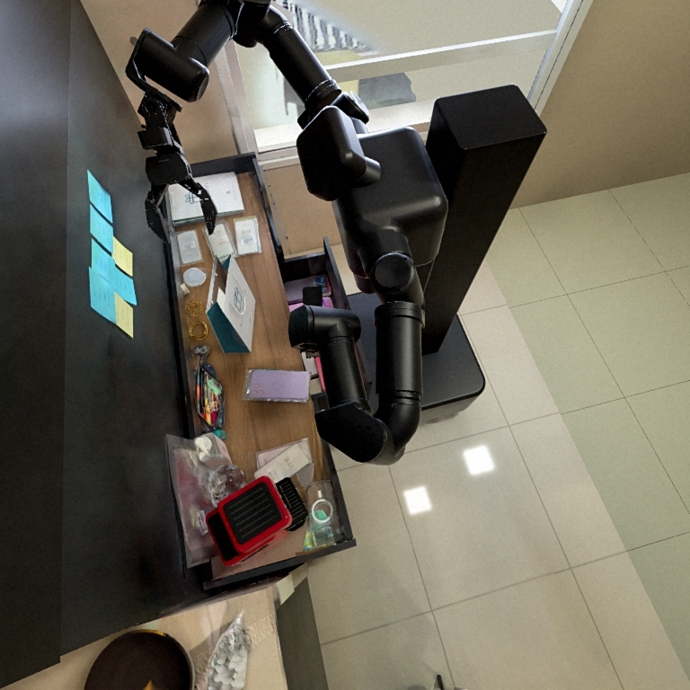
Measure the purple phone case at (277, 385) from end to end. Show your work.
True span ≈ 18.7 cm
Endpoints: (243, 384), (308, 386)
Span in pixels = √((308 − 243)² + (386 − 384)²) = 65 px
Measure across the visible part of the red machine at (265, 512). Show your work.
True span ≈ 21.1 cm
Endpoints: (213, 540), (299, 494)
Span in pixels = √((299 − 213)² + (540 − 494)²) = 98 px
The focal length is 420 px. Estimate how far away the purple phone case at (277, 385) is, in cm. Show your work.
Depth = focal length × true span / span in pixels = 420 × 18.7 / 65 = 120.8 cm
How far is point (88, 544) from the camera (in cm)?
58.7
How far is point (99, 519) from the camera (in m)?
0.63
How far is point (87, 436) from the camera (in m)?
0.65
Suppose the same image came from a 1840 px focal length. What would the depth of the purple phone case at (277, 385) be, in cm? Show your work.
Depth = focal length × true span / span in pixels = 1840 × 18.7 / 65 = 529.4 cm
